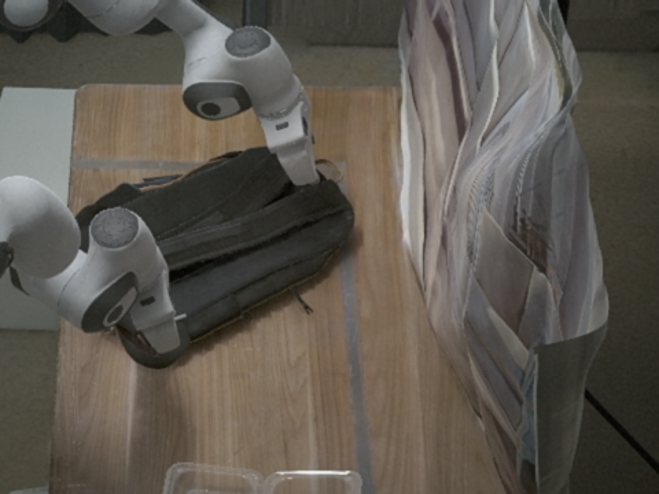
The camera is separated from pixel 276,147 by 3.8 meters.
Pixel 365,373 lies at roughly 3.8 meters from the camera.
Seen from the camera, pixel 84,144 lies at a depth of 4.2 meters.
Measured from the camera, pixel 282,170 is 4.0 meters away.
In camera coordinates, pixel 150,262 has a depth of 3.5 meters.
From the look of it, pixel 453,13 is 4.0 meters from the camera.
